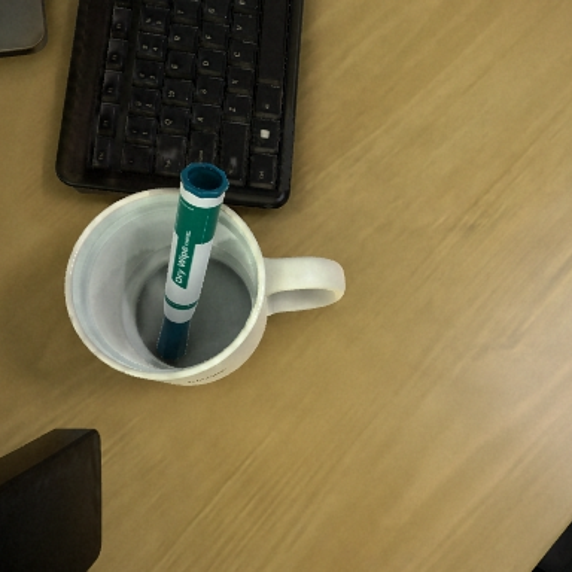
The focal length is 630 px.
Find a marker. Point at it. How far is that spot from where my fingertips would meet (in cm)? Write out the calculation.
Where the fingertips would meet: pixel (356, 469), depth ≈ 11.8 cm
Marker: pixel (180, 279), depth ≈ 30.4 cm
Forward = object depth - fingertip depth = 30.4 - 11.8 = 18.6 cm
Right of the fingertips ≈ -8.1 cm
Down from the fingertips ≈ -3.8 cm
Straight-line distance = sqrt(forward^2 + right^2 + down^2) = sqrt(18.6^2 + (-8.1)^2 + (-3.8)^2) = 20.6 cm
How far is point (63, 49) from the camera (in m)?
0.416
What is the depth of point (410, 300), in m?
0.407
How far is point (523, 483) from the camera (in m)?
0.392
